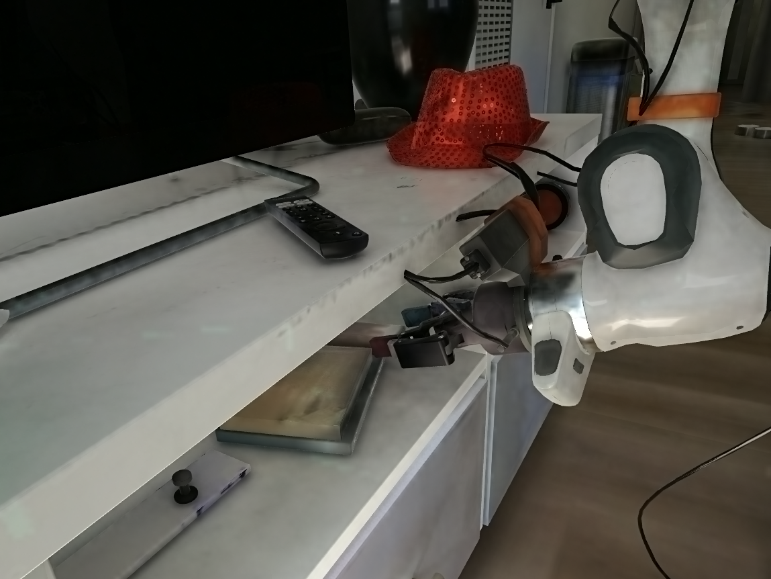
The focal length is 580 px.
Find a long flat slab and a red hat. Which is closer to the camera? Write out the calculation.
Long flat slab: at (104, 564), depth ≈ 42.3 cm
Red hat: at (455, 123), depth ≈ 68.4 cm
Comparison: 42.3 < 68.4
Closer: long flat slab
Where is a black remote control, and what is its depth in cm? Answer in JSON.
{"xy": [300, 209], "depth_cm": 48.1}
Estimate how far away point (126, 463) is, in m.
0.250
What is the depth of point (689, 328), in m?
0.447
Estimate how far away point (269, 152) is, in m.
0.864
